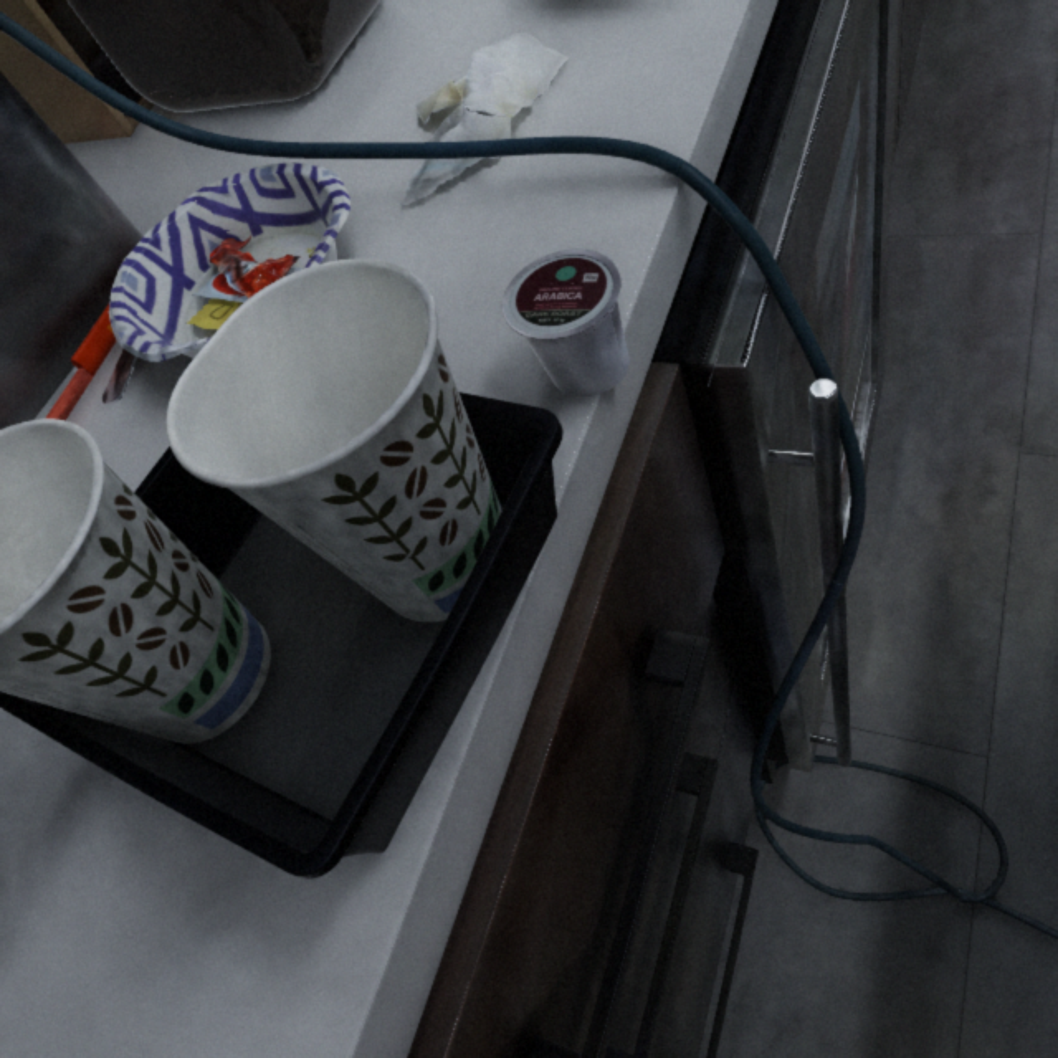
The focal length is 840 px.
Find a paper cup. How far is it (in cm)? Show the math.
Pixel: (359, 463)
Edge pixels: (289, 533), (437, 312)
Span in the image = √((437 − 289)² + (533 − 312)²) = 266 px
Real span ≈ 8.2 cm
Depth = focal length × real span / span in the image = 840 × 8.2 / 266 = 25.9 cm
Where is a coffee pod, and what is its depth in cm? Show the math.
Pixel: (552, 303)
Edge pixels: (557, 251), (572, 396)
Span in the image = √((572 − 557)² + (396 − 251)²) = 146 px
Real span ≈ 6.1 cm
Depth = focal length × real span / span in the image = 840 × 6.1 / 146 = 35.1 cm
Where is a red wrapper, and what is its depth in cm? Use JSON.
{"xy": [237, 266], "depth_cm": 48.4}
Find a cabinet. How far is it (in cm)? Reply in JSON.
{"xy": [557, 792], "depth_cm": 34.8}
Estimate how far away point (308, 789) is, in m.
0.308
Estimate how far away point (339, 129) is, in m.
0.570
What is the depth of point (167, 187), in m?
0.605
